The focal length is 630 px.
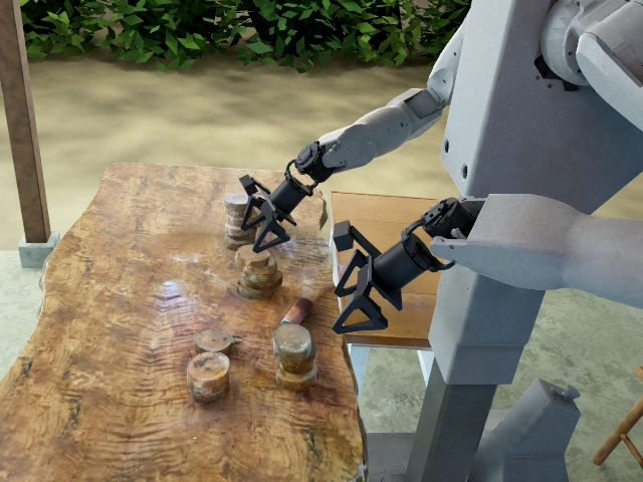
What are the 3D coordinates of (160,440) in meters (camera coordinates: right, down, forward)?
(-0.267, 0.330, 1.045)

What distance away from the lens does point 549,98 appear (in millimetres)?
1049

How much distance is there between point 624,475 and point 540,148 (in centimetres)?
159.7

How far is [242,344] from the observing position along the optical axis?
127.1 cm

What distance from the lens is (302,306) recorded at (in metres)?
1.359

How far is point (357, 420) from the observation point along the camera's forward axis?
3.695ft

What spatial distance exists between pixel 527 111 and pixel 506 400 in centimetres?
165.6

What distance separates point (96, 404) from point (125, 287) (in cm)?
35.2

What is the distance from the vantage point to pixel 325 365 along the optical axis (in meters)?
1.243

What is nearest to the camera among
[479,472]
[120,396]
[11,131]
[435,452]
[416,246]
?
[416,246]

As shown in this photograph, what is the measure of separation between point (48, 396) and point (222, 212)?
754 millimetres

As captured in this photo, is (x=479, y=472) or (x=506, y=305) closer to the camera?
(x=506, y=305)

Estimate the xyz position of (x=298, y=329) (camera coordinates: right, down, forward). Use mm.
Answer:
(-43, 169, 1198)

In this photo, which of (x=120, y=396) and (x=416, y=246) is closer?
(x=416, y=246)

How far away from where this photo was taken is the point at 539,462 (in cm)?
159.0

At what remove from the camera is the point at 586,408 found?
244.4 centimetres

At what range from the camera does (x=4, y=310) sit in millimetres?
2605
